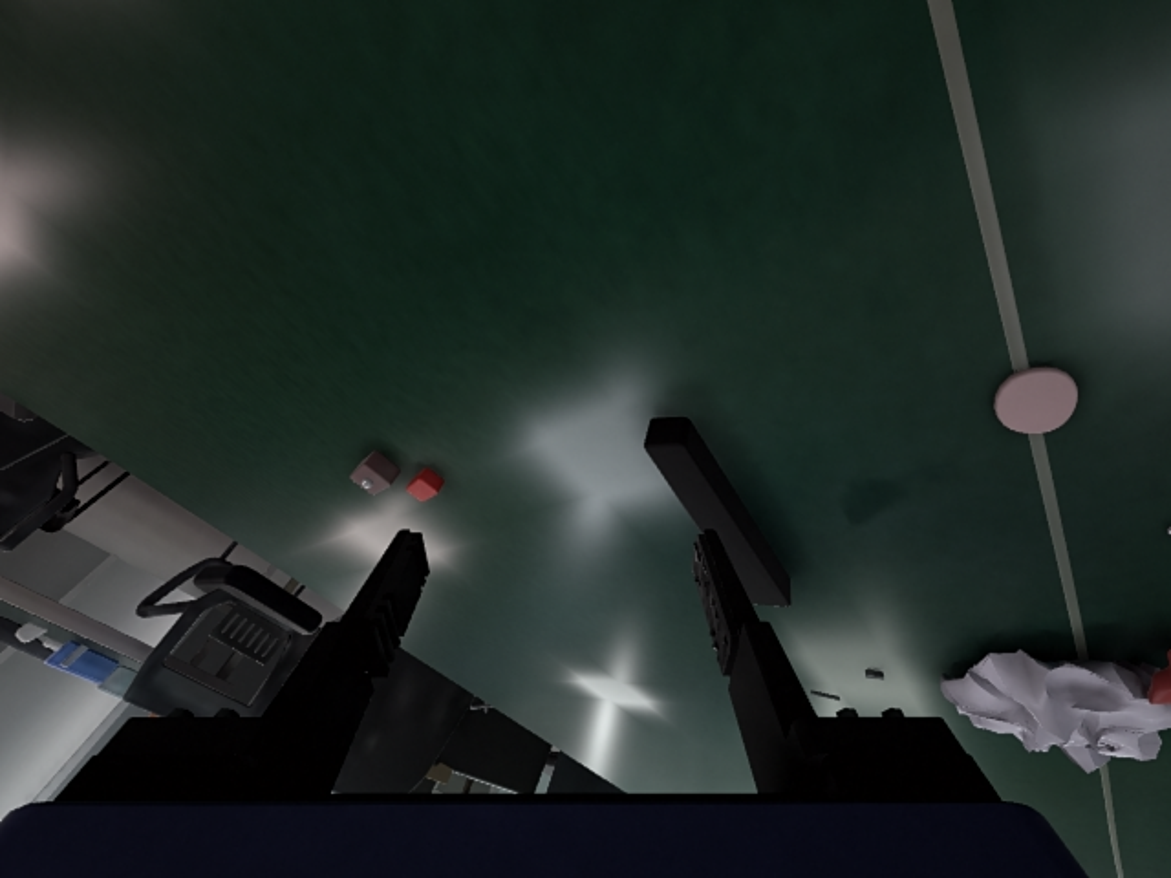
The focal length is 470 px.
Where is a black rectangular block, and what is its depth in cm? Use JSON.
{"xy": [683, 452], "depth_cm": 19.0}
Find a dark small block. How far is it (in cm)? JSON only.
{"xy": [374, 481], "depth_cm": 28.3}
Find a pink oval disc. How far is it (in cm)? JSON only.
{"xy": [1014, 401], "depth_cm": 15.4}
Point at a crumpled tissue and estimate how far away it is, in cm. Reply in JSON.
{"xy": [1087, 716], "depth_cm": 23.5}
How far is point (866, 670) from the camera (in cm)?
30.6
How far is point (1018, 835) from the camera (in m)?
0.06
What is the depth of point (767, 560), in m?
0.23
